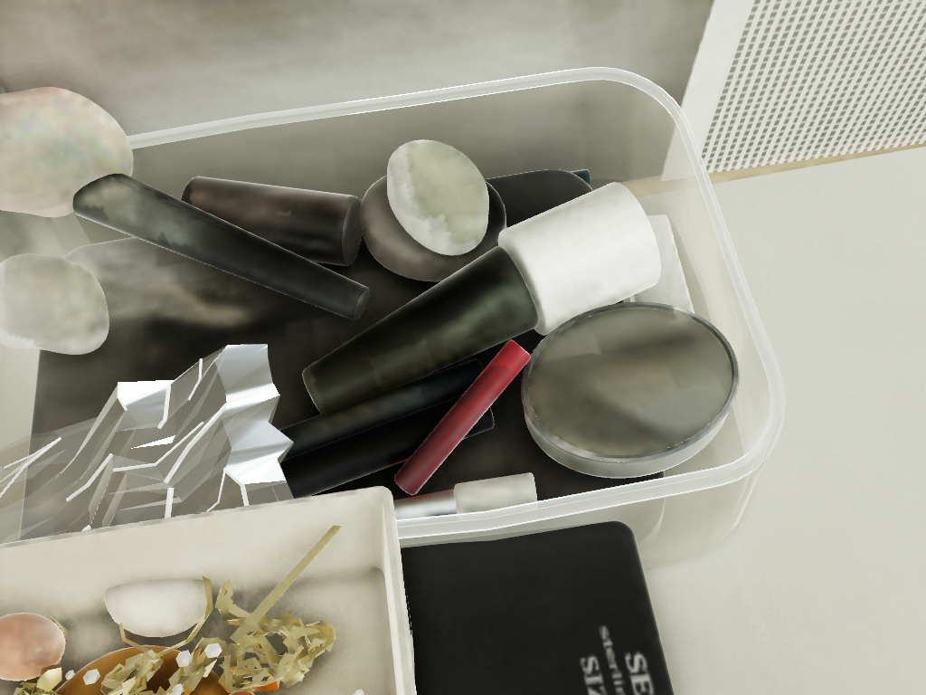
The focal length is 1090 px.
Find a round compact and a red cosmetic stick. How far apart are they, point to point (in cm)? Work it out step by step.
Round compact: pixel (634, 371), depth ≈ 29.3 cm
Red cosmetic stick: pixel (497, 375), depth ≈ 28.8 cm
Offset in the image plane ≈ 3.7 cm
Depth offset = 29.3 - 28.8 = 0.5 cm
Distance = √(offset in the image plane² + depth offset²) = √(3.7² + 0.5²) = 3.7 cm
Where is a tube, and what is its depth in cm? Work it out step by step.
Location: (543, 264)
Edges: (304, 383), (649, 224)
Apparent size = √((649 - 304)² + (383 - 224)²) = 380 px
Real size ≈ 10.4 cm
Depth = focal length · real size / apparent size = 1090 · 10.4 / 380 = 29.8 cm
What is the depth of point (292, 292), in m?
0.314
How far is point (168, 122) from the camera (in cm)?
35.2
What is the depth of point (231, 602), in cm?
24.4
